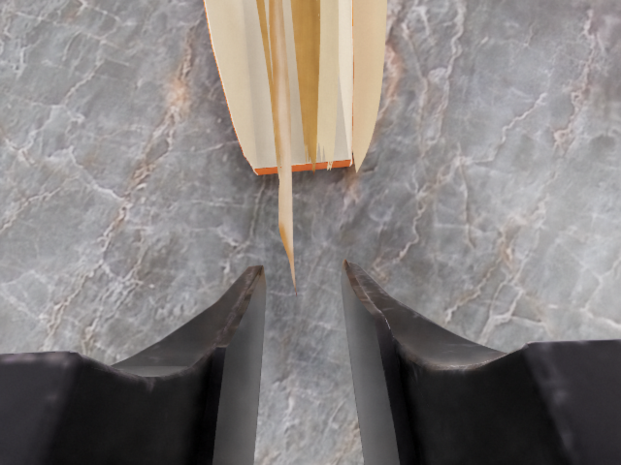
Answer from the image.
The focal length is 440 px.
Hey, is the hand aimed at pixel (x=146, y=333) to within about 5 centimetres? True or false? false
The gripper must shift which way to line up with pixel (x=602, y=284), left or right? I'm going with right.
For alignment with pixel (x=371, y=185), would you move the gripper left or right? That's right.
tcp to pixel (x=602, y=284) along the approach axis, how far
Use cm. Roughly 3 centimetres ahead of the tips.
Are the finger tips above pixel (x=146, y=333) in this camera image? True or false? True.
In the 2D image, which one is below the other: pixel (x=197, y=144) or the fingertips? In the 2D image, the fingertips are below pixel (x=197, y=144).
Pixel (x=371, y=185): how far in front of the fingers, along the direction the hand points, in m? Around 0.08 metres to go.
